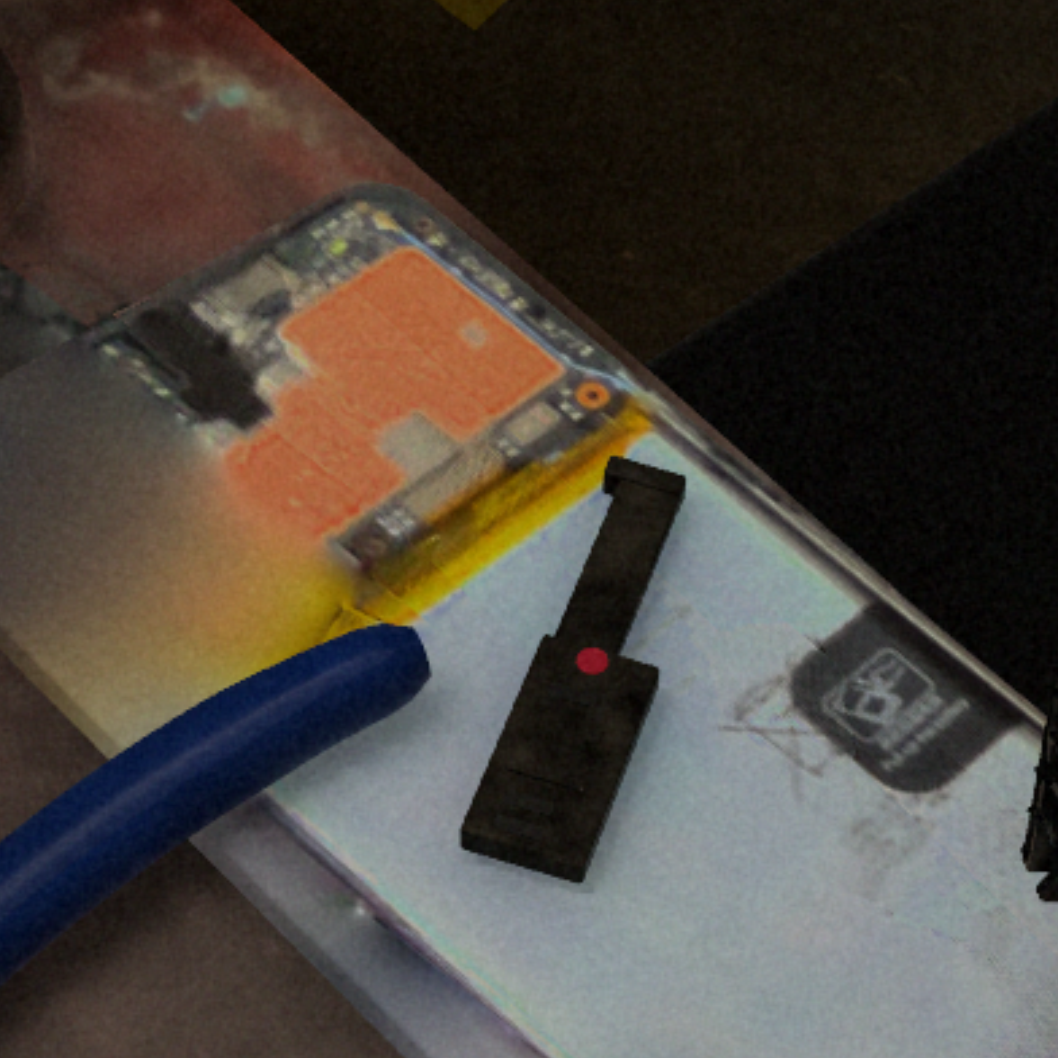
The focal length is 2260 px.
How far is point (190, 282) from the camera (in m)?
0.266
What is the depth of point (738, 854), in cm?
23.2
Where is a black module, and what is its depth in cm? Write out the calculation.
Pixel: (570, 700)
Edges: (537, 648), (655, 695)
Apparent size = √((655 - 537)² + (695 - 648)²) = 127 px
Real size ≈ 1.3 cm
Distance = focal length · real size / apparent size = 2260 · 1.3 / 127 = 23.1 cm
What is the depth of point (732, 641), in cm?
24.7
